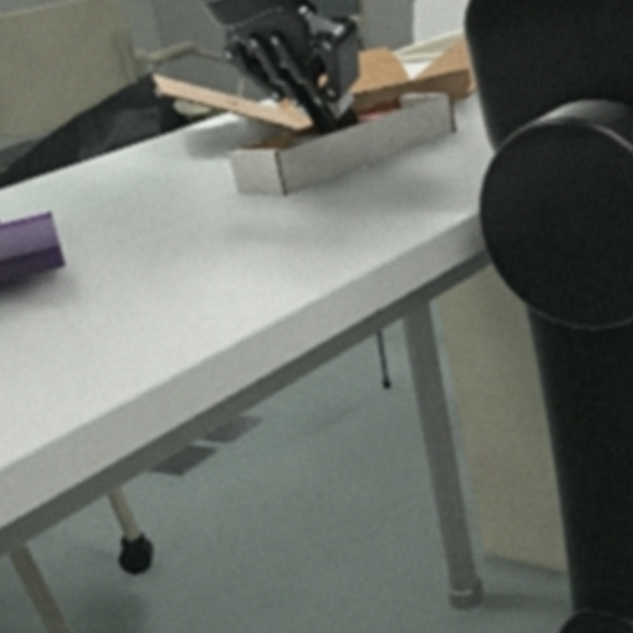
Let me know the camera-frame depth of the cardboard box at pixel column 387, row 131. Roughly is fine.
About 3 feet.

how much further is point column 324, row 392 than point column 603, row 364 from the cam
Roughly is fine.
About 6 feet.

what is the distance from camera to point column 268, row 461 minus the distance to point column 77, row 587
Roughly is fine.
About 1 foot.

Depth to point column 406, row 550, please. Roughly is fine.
About 6 feet.

